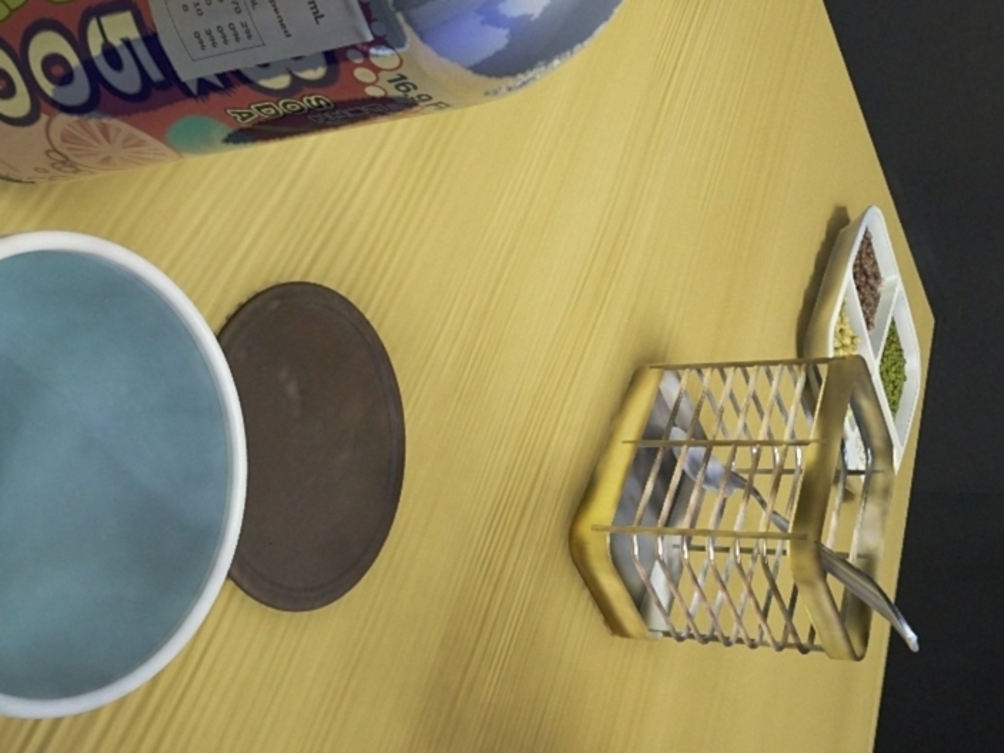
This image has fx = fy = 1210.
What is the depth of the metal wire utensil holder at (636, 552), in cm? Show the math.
True span ≈ 13.3 cm
Edge pixels: (588, 481), (889, 511)
Span in the image = √((889 − 588)² + (511 − 481)²) = 302 px
Depth = focal length × true span ÷ span in the image = 1210 × 13.3 ÷ 302 = 53.3 cm
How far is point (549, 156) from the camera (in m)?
0.51
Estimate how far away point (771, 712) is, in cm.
67.6
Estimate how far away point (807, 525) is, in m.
0.45
